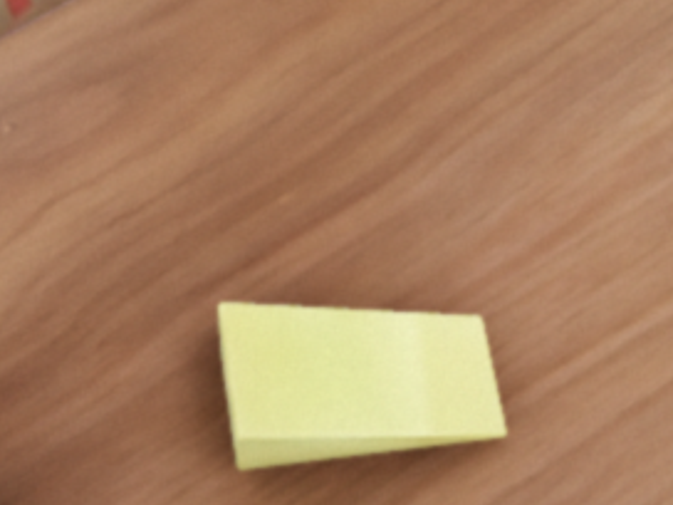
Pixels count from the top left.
> How far is the yellow triangular block located at <293, 407> from where the picture was taken? (Unit: mm)
That's 215 millimeters.
> How far is pixel <122, 486> from where the picture was taken? (Unit: mm)
That's 227 millimeters.
> How far is pixel <548, 305> from where the picture was taken? (Unit: mm)
That's 254 millimeters.
> How far is pixel <619, 228> from where the picture was taken? (Unit: mm)
That's 264 millimeters.
> How far is pixel <436, 491> from where the picture was taken? (Unit: mm)
That's 233 millimeters.
> How far is pixel <451, 394> from where the picture was taken? (Unit: mm)
That's 235 millimeters.
> How far does pixel <152, 162> lie from the point of view of this shot? (Unit: mm)
About 262 millimeters.
> dist the yellow triangular block located at <293, 407> to pixel <152, 162>? (Unit: mm)
About 80 millimeters.
